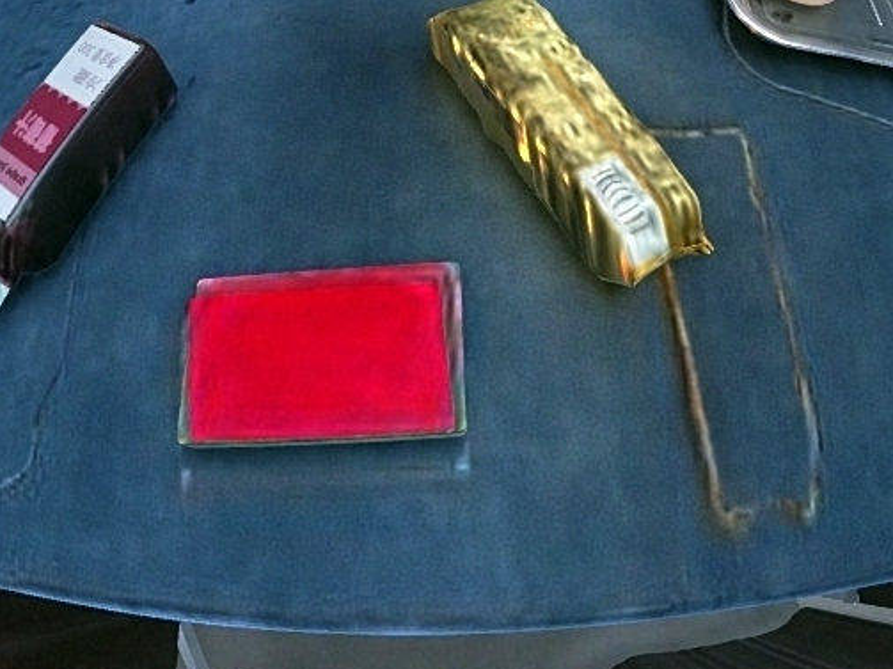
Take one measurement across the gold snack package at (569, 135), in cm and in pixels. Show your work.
True size ~ 5.9 cm
Opposite edges: (520, 174), (619, 97)
Size in the image = sqrt((619 - 520)**2 + (174 - 97)**2) = 125 px
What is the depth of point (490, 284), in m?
0.29
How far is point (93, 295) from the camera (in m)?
0.27
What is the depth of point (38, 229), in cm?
23.8
